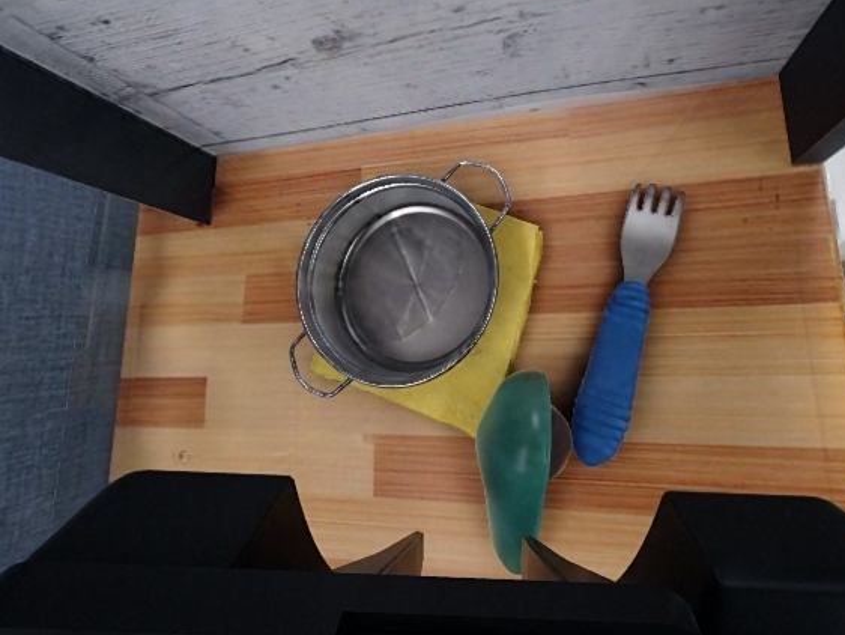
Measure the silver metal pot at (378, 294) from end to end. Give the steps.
Real size ≈ 10.0 cm
Endpoints: (389, 388), (409, 173)
Size in the image = √((409 − 389)² + (388 − 173)²) = 216 px
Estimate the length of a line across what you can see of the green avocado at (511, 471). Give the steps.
Real size ≈ 6.8 cm
Endpoints: (489, 530), (547, 379)
Size in the image = √((547 − 489)² + (530 − 379)²) = 162 px
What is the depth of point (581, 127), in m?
0.224
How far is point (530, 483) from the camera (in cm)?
15.4
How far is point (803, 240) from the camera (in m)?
0.192
